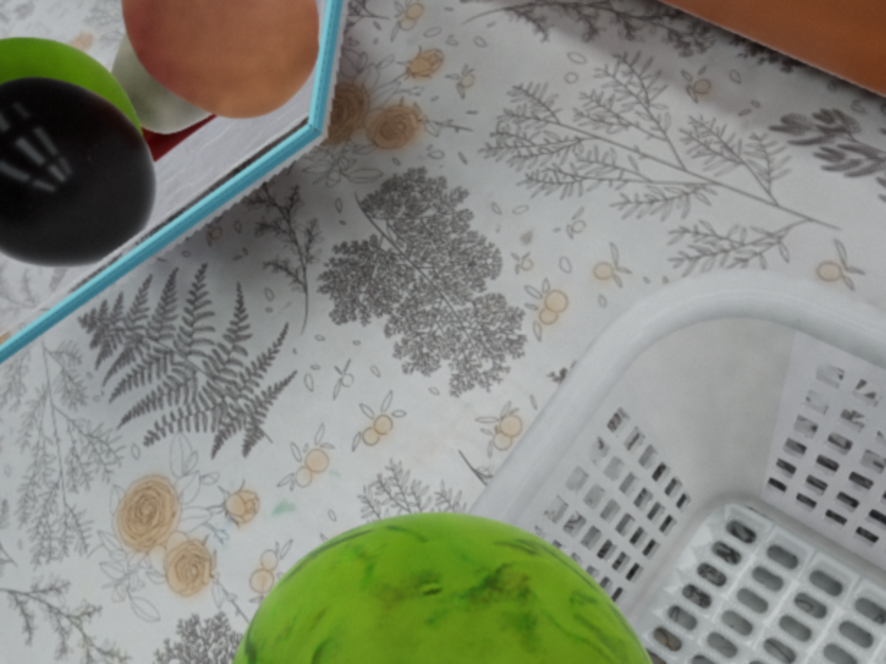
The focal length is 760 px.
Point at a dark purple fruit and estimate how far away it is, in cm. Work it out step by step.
Pixel: (15, 146)
Edge pixels: (54, 79), (54, 268)
Apparent span = 268 - 79 = 189 px
Real span ~ 6.3 cm
Distance = focal length * real span / apparent span = 760 * 6.3 / 189 = 25.3 cm
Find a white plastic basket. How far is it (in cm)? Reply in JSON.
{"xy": [756, 344], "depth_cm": 21.0}
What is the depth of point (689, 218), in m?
0.328
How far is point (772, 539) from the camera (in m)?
0.273
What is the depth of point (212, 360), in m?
0.401
